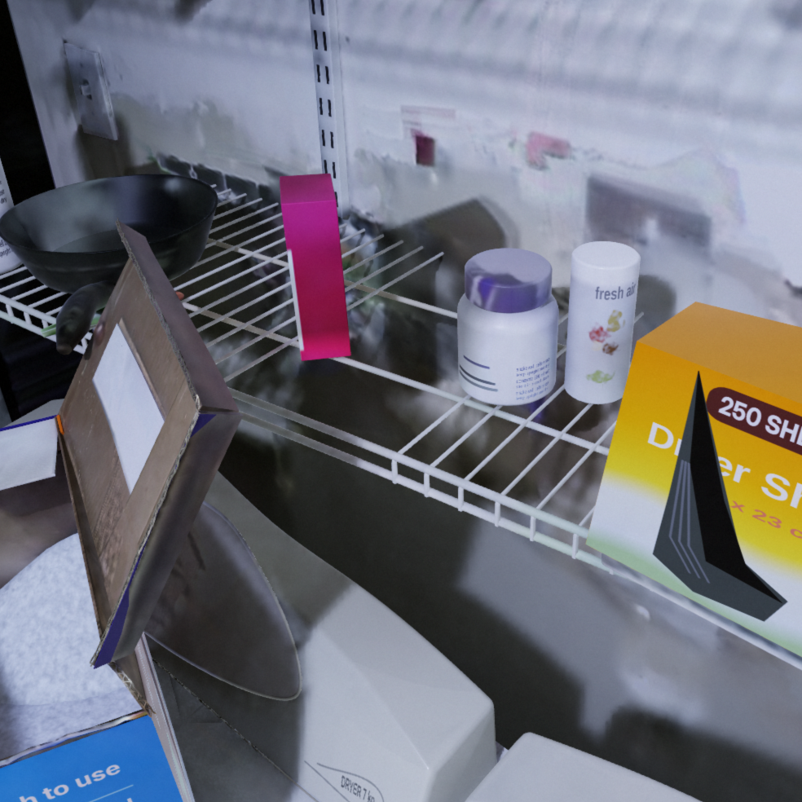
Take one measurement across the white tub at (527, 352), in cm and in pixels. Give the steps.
Real size ≈ 7.4 cm
Opposite edges: (458, 349), (557, 349)
Size in pixels = 557 - 458 = 99 px
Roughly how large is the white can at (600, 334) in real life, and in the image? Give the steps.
Real size ≈ 12.0 cm
Opposite edges: (597, 404), (606, 241)
Size in pixels = √((606 - 597)² + (404 - 241)²) = 163 px
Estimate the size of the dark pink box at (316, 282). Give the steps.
Real size ≈ 14.5 cm
Opposite edges: (305, 174), (324, 358)
Size in pixels = √((324 - 305)² + (358 - 174)²) = 185 px
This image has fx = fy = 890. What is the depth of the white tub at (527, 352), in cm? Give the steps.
Distance from the camera = focal length · real size / size in pixels = 890 · 7.4 / 99 = 66.5 cm
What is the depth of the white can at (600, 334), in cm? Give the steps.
Distance from the camera = focal length · real size / size in pixels = 890 · 12.0 / 163 = 65.5 cm
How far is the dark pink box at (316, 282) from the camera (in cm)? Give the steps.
Distance from the camera = focal length · real size / size in pixels = 890 · 14.5 / 185 = 69.8 cm
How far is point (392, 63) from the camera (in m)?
0.843
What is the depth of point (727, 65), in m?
0.663
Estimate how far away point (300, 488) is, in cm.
126.5
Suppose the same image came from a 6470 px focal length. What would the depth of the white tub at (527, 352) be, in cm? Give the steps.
Distance from the camera = focal length · real size / size in pixels = 6470 · 7.4 / 99 = 483.6 cm
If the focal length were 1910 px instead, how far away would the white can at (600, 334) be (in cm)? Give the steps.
Distance from the camera = focal length · real size / size in pixels = 1910 · 12.0 / 163 = 140.6 cm
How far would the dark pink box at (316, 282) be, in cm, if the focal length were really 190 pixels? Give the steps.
Distance from the camera = focal length · real size / size in pixels = 190 · 14.5 / 185 = 14.9 cm
